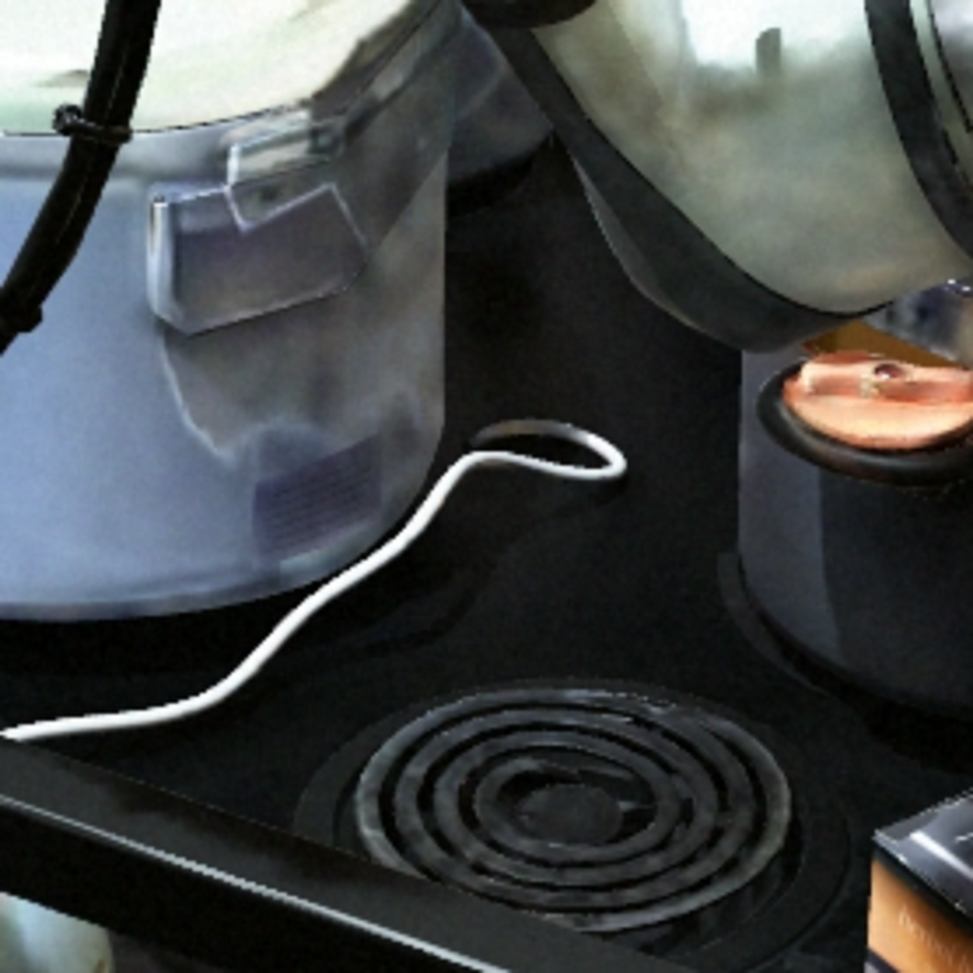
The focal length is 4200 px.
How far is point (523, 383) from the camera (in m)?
1.708
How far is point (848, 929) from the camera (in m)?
1.411
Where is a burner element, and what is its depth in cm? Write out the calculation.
Location: (554, 841)
Edges: (361, 776), (783, 843)
Span in the image = sqrt((783 - 361)^2 + (843 - 776)^2) = 427 px
Real span: about 14.8 cm
Distance from the camera = focal length * real span / span in the image = 4200 * 14.8 / 427 = 145.6 cm
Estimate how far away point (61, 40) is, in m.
1.376
